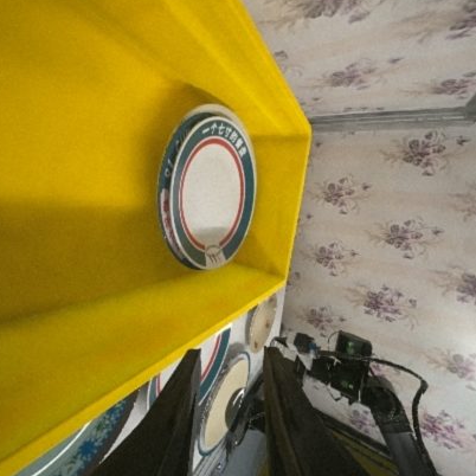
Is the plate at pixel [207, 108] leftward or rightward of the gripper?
Left.
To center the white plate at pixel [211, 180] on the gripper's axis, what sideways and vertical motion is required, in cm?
Left: 3.1 cm, then up: 3.1 cm.
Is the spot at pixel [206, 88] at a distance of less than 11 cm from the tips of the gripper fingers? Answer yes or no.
No.
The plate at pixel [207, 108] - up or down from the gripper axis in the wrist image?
Up.
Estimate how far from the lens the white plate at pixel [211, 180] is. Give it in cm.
28.3 cm.
